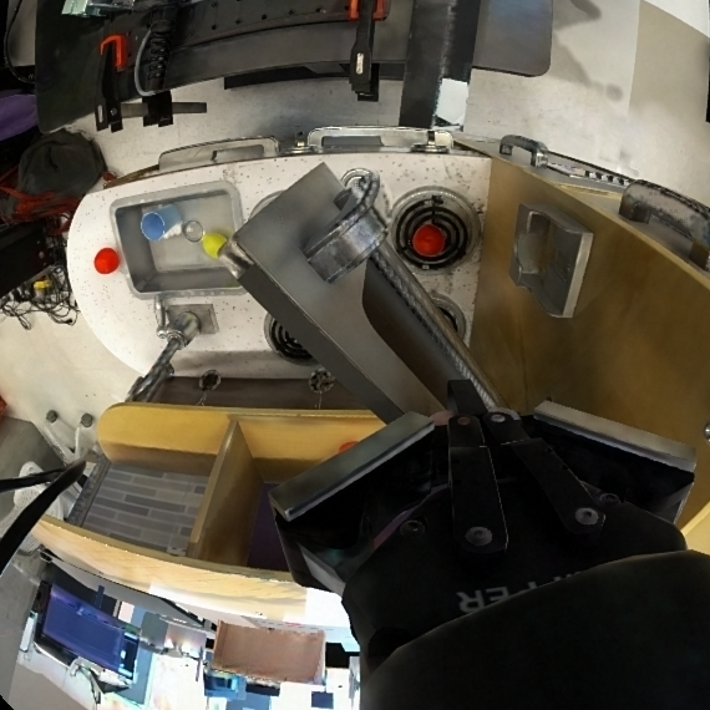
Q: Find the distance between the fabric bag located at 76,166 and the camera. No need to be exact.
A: roughly 81 cm
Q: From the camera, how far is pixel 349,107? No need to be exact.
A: roughly 84 cm
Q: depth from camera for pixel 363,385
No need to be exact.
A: roughly 13 cm
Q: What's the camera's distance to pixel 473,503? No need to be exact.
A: roughly 8 cm
